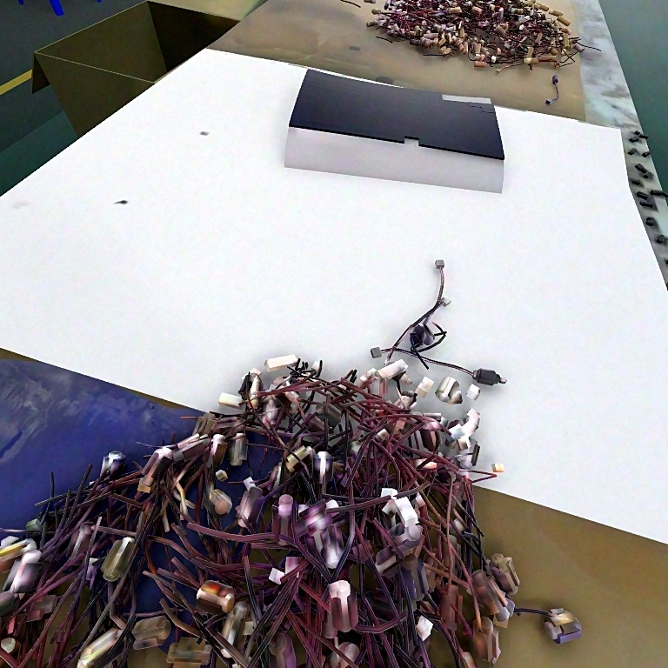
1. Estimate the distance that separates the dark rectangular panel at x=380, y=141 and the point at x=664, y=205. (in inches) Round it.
about 8 inches
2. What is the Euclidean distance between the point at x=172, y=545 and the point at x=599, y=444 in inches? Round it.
about 7 inches
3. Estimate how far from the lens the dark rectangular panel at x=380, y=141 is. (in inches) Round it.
about 10 inches
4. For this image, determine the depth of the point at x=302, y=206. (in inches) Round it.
about 9 inches
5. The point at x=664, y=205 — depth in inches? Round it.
about 10 inches
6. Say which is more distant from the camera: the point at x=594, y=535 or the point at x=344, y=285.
the point at x=344, y=285
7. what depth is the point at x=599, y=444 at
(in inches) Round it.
about 6 inches
